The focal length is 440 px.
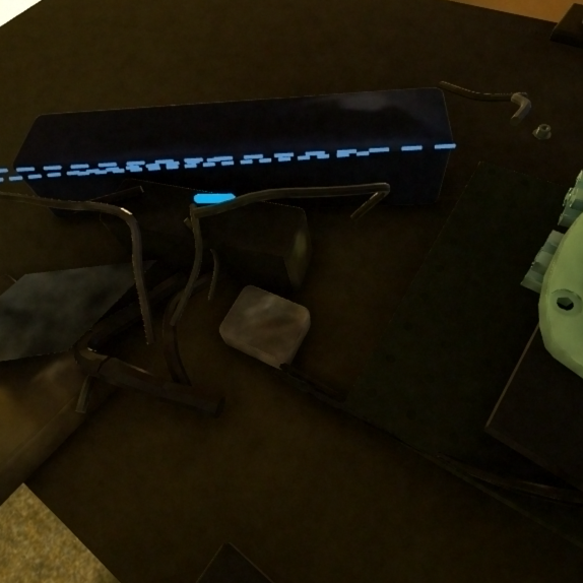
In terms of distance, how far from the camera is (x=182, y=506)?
26.0 cm

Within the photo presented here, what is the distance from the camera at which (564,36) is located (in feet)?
1.390

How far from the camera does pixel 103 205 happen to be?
0.928ft

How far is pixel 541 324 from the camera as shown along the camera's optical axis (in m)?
0.242

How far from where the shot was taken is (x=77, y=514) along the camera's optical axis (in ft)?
0.868

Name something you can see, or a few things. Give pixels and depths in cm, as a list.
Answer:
- sheet (37, 318): 30.4 cm
- power brick (268, 320): 29.3 cm

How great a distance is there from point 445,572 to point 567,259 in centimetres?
18.3

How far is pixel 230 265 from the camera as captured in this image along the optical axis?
31.3 cm

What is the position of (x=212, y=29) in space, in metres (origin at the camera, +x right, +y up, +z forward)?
(-0.093, 0.311, 0.515)

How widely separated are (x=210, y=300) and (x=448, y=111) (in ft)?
0.937

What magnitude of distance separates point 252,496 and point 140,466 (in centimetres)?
7.3

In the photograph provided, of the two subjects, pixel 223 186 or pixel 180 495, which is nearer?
pixel 180 495

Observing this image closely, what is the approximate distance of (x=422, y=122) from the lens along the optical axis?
309 mm

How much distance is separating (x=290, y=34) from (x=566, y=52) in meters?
0.283

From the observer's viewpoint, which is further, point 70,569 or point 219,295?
point 70,569

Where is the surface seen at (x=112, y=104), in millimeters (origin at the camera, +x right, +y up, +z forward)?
(-191, 200, 463)

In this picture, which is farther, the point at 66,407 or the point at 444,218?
the point at 444,218

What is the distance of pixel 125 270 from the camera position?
318 mm
